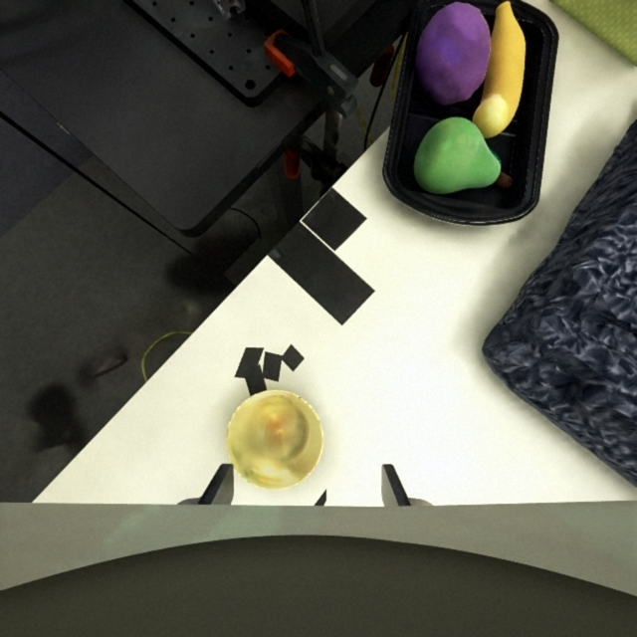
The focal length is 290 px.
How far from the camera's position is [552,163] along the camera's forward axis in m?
0.313

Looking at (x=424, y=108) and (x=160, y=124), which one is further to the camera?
(x=424, y=108)

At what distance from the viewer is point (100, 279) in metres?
1.074

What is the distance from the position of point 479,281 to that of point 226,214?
103.0cm

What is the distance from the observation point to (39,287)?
106.7cm

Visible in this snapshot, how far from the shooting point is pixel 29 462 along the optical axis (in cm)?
100.4

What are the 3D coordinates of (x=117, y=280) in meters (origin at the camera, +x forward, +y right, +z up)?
(1.075, -0.750, 0.143)

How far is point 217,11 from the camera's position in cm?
28.4

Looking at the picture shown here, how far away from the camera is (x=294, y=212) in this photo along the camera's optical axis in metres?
0.954

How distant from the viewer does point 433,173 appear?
0.857 feet

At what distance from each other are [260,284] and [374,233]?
13.0cm

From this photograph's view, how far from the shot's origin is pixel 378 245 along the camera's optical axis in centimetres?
29.9

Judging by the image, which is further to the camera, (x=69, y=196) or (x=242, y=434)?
(x=69, y=196)

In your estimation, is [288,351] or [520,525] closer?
[520,525]

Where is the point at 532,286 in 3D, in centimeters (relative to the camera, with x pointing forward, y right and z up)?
(26.6, 19.8, 3.0)

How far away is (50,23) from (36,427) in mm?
1233

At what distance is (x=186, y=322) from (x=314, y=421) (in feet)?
3.100
